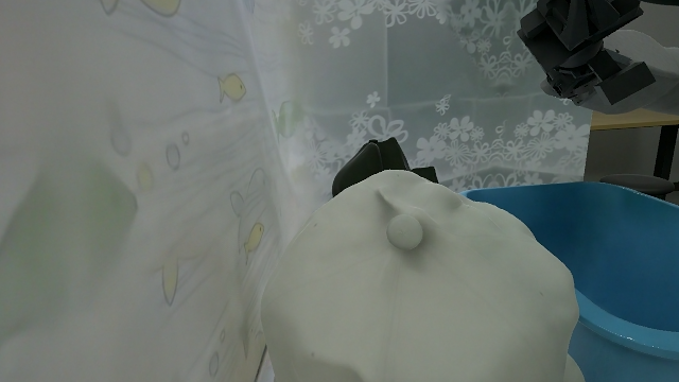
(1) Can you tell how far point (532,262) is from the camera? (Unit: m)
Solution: 0.172
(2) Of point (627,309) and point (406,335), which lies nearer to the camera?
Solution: point (406,335)
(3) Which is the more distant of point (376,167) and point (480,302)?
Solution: point (376,167)
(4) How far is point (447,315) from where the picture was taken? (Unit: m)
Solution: 0.139
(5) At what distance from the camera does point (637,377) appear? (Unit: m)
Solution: 0.231
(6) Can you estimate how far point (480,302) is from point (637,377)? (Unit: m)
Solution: 0.178
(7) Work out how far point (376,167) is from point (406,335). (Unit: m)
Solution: 0.397
